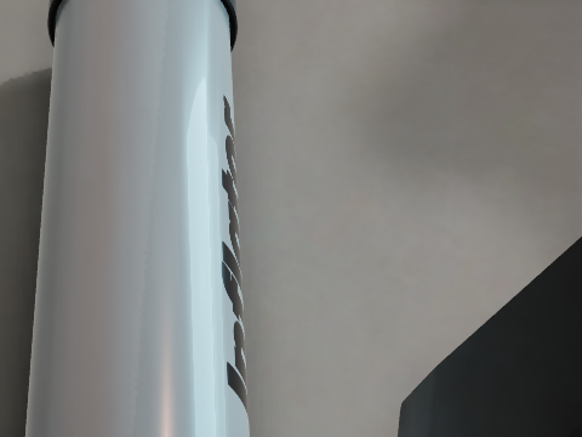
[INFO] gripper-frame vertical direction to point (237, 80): up
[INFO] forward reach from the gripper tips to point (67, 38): 7 centimeters
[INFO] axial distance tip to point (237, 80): 10 centimeters
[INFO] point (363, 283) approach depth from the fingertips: 6 centimeters
